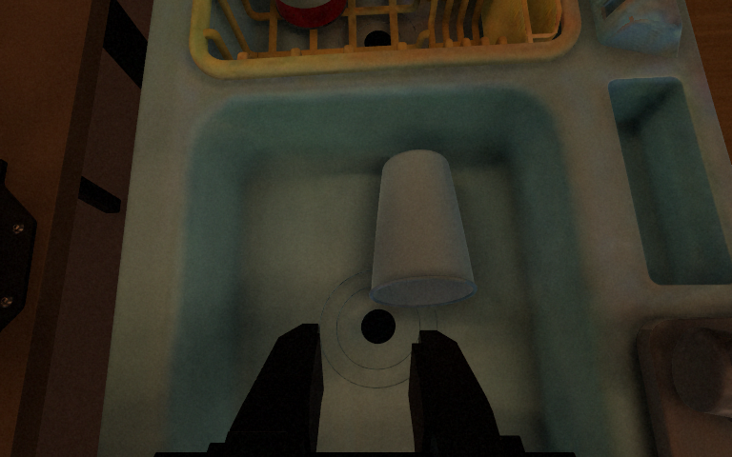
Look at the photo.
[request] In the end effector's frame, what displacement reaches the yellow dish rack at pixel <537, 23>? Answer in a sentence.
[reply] The hand-frame displacement from the fingertips to the yellow dish rack at pixel <537, 23> is 3.4 inches to the right, 3.1 inches up and 5.8 inches forward.
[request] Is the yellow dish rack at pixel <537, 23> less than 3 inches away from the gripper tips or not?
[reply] Nope
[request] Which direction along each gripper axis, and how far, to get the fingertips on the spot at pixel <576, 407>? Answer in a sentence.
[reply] The TCP reaches the spot at pixel <576, 407> after a tool-frame translation of 3.4 inches to the right, 2.1 inches down and 0.8 inches forward.
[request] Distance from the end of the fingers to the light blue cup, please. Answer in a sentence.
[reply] The fingertips are 2.5 inches from the light blue cup.
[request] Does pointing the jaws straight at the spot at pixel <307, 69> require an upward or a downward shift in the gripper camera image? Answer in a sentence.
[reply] Nudge it up.
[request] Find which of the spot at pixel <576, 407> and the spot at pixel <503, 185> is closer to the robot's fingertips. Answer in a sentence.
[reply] The spot at pixel <576, 407> is closer.
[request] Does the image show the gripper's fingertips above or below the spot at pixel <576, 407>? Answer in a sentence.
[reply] In the image, the gripper's fingertips are above the spot at pixel <576, 407>.
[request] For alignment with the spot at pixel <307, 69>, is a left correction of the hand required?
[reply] Yep
